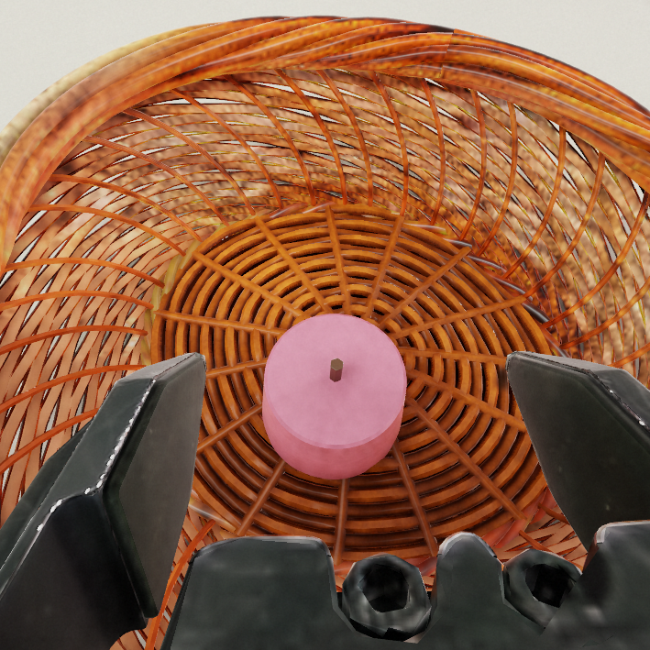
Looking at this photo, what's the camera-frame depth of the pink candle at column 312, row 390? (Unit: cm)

15.9 cm

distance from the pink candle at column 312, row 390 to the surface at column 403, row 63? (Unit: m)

0.133 m

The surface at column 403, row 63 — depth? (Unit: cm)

18.8 cm

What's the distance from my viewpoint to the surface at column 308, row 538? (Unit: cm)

3.2 cm

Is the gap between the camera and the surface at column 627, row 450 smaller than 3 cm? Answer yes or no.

No

